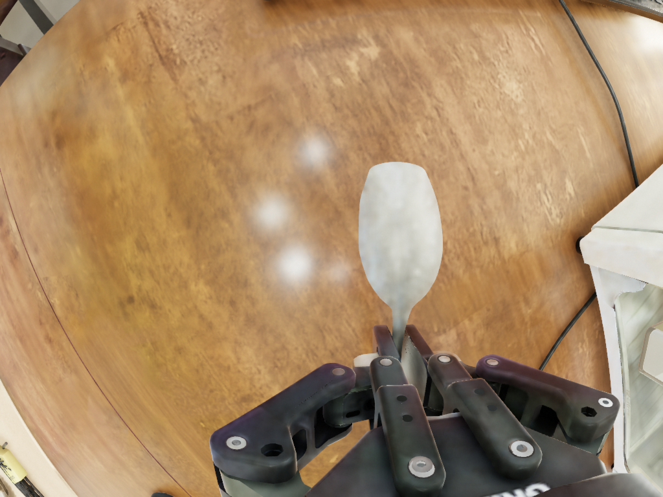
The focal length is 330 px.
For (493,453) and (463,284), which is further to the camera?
(463,284)

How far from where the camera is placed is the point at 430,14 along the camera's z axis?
0.606 feet

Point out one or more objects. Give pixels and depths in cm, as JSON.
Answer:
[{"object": "silver spoon", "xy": [390, 249], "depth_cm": 13.4}]

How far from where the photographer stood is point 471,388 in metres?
0.09

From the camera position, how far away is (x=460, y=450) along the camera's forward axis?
0.233 ft

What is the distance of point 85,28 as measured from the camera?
182 millimetres

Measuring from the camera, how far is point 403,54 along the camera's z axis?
0.623 ft

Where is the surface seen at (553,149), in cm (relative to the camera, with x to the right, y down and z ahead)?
(16.1, -7.2, 19.7)

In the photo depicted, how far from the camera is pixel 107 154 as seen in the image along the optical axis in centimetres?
19.9

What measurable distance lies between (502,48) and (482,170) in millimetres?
96

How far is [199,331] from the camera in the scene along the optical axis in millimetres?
218

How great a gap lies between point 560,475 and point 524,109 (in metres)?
0.22

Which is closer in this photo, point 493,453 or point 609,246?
point 493,453

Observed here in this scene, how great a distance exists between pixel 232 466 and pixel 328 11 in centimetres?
24.5

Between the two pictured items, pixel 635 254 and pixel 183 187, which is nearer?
pixel 635 254

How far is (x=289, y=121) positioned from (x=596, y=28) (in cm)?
28.3

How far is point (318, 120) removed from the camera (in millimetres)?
197

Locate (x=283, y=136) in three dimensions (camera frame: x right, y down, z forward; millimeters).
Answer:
(-30, -70, 199)
